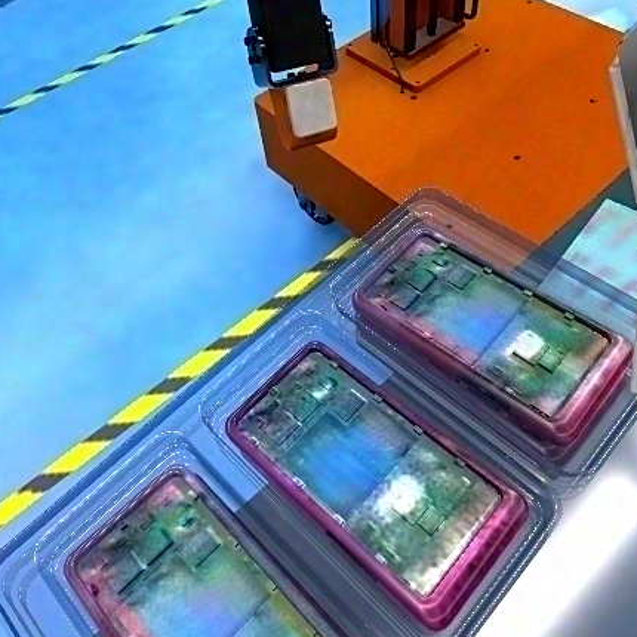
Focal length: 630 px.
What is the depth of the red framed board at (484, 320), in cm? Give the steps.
Physical size ~ 12.3 cm
Edge pixels: (388, 256), (604, 400)
Apparent size = sqrt((604 - 388)**2 + (400 - 256)**2) = 260 px
Depth = focal length * physical size / apparent size = 630 * 12.3 / 260 = 29.8 cm
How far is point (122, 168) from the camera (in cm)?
154.6
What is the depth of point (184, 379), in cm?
116.2
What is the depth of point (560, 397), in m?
0.277
